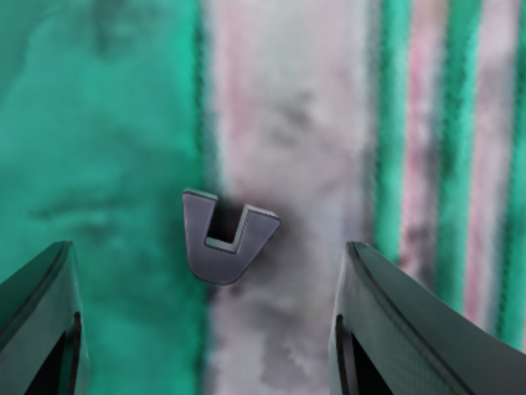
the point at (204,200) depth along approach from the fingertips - 1.0 centimeters
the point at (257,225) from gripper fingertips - 1.3 centimeters
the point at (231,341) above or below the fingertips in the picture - below
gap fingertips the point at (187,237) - 0.8 centimeters
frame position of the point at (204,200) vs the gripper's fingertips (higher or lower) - higher
